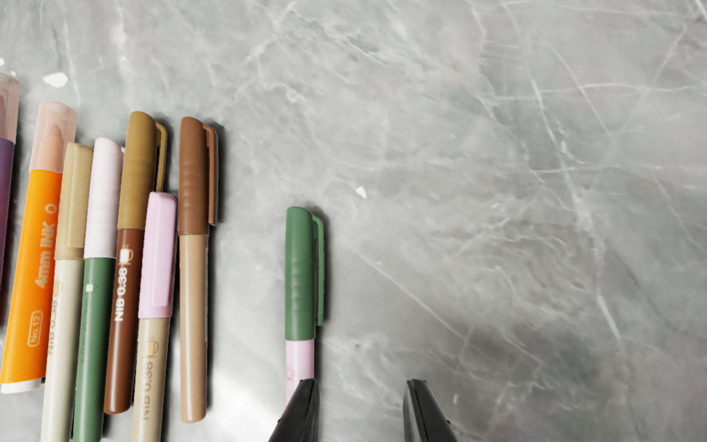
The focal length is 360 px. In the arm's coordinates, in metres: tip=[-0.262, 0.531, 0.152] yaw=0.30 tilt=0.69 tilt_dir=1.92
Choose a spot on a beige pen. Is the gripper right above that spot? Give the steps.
Beige pen: pixel (148, 363)
Going straight down, the gripper lands at: (366, 357)
Offset right in the picture ≈ -0.092 m
Offset up in the picture ≈ -0.003 m
Picture right, in the arm's axes = (cos(yaw), sin(yaw)) = (cos(0.30), sin(0.30)) = (0.955, 0.296)
Picture up, in the arm's axes = (-sin(yaw), cos(yaw)) = (-0.296, 0.955)
Move = offset right × picture right + offset up × picture up = -0.092 × (0.955, 0.296) + (-0.003) × (-0.296, 0.955) = (-0.087, -0.030) m
Target = tip + move = (-0.262, 0.531) + (-0.087, -0.030) = (-0.349, 0.501) m
Distance to move = √((-0.087)² + (-0.030)²) = 0.092 m
Lined up (within 0.02 m)? 0.092 ≥ 0.02, so no
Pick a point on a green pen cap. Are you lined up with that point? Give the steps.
Green pen cap: pixel (311, 284)
Going straight down, the gripper lands at: (366, 357)
Offset right in the picture ≈ -0.024 m
Offset up in the picture ≈ 0.031 m
Picture right, in the arm's axes = (cos(yaw), sin(yaw)) = (cos(0.30), sin(0.30)) = (0.955, 0.296)
Picture up, in the arm's axes = (-sin(yaw), cos(yaw)) = (-0.296, 0.955)
Move = offset right × picture right + offset up × picture up = -0.024 × (0.955, 0.296) + 0.031 × (-0.296, 0.955) = (-0.032, 0.023) m
Target = tip + move = (-0.262, 0.531) + (-0.032, 0.023) = (-0.294, 0.554) m
Distance to move = √((-0.032)² + 0.023²) = 0.039 m
Lined up (within 0.02 m)? 0.039 ≥ 0.02, so no
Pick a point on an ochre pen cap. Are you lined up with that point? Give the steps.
Ochre pen cap: pixel (148, 137)
Going straight down, the gripper lands at: (366, 357)
Offset right in the picture ≈ -0.105 m
Offset up in the picture ≈ 0.100 m
Picture right, in the arm's axes = (cos(yaw), sin(yaw)) = (cos(0.30), sin(0.30)) = (0.955, 0.296)
Picture up, in the arm's axes = (-sin(yaw), cos(yaw)) = (-0.296, 0.955)
Move = offset right × picture right + offset up × picture up = -0.105 × (0.955, 0.296) + 0.100 × (-0.296, 0.955) = (-0.130, 0.064) m
Target = tip + move = (-0.262, 0.531) + (-0.130, 0.064) = (-0.392, 0.595) m
Distance to move = √((-0.130)² + 0.064²) = 0.145 m
Lined up (within 0.02 m)? 0.145 ≥ 0.02, so no
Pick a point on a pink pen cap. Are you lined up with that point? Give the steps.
Pink pen cap: pixel (158, 213)
Going straight down, the gripper lands at: (366, 357)
Offset right in the picture ≈ -0.092 m
Offset up in the picture ≈ 0.061 m
Picture right, in the arm's axes = (cos(yaw), sin(yaw)) = (cos(0.30), sin(0.30)) = (0.955, 0.296)
Picture up, in the arm's axes = (-sin(yaw), cos(yaw)) = (-0.296, 0.955)
Move = offset right × picture right + offset up × picture up = -0.092 × (0.955, 0.296) + 0.061 × (-0.296, 0.955) = (-0.106, 0.031) m
Target = tip + move = (-0.262, 0.531) + (-0.106, 0.031) = (-0.368, 0.562) m
Distance to move = √((-0.106)² + 0.031²) = 0.110 m
Lined up (within 0.02 m)? 0.110 ≥ 0.02, so no
